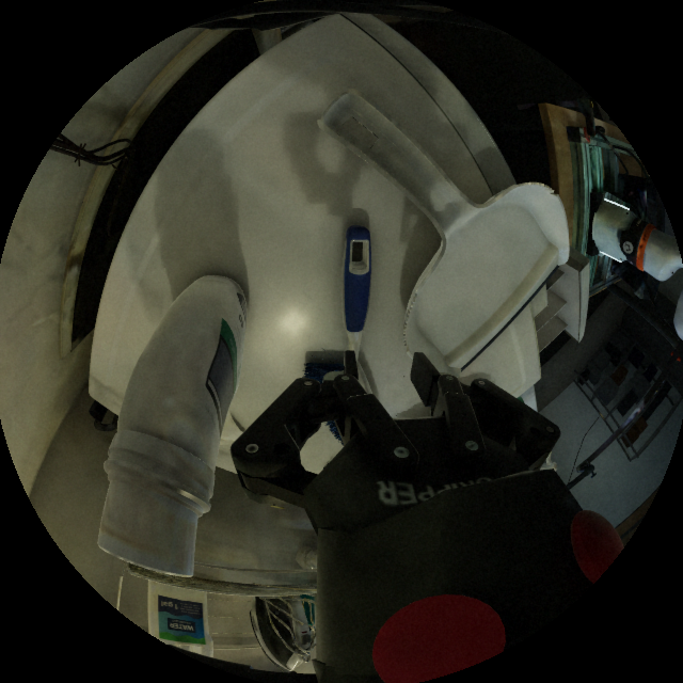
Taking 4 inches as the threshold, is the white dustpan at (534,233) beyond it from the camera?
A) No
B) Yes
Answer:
B
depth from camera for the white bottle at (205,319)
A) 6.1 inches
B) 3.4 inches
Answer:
A
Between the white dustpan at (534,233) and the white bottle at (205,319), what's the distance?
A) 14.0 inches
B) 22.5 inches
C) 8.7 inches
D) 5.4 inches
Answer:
A
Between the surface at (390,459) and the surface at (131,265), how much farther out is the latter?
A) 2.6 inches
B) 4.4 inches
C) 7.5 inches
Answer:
B
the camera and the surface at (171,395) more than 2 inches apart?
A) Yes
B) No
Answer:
A
